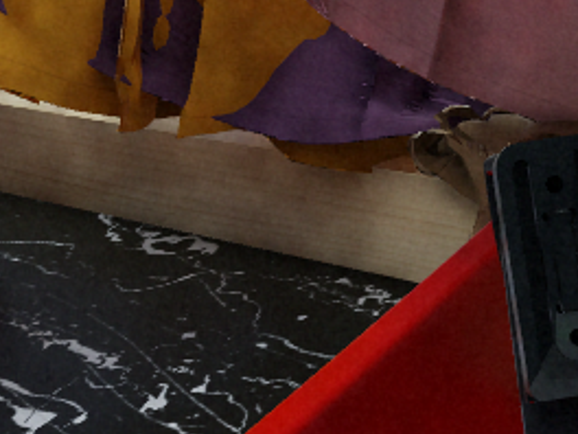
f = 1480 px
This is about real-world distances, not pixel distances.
From the spot at (513, 207) to the spot at (224, 191) it is 432 millimeters.
Measured in 3D, the distance from the spot at (471, 281) to the spot at (406, 73) is 172 millimeters.
The picture puts the spot at (263, 281) at a depth of 678 millimeters.
Of the spot at (555, 12) and the spot at (224, 191), the more remote from the camera is the spot at (224, 191).
In camera coordinates, the spot at (471, 281) has a depth of 474 millimeters.
